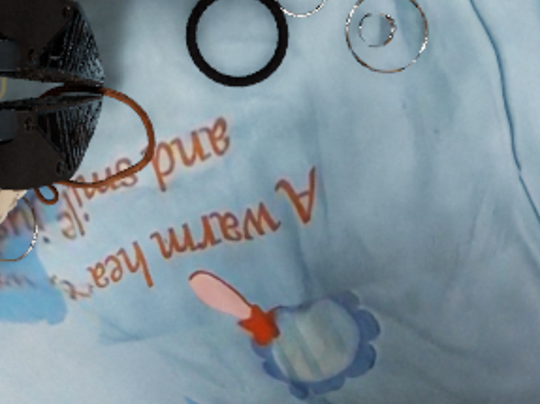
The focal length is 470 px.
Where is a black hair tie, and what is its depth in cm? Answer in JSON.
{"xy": [251, 81], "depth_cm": 24.5}
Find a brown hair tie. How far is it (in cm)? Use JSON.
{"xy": [147, 126], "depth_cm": 18.9}
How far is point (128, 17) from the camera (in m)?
0.241
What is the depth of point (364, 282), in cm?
24.0
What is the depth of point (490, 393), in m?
0.230
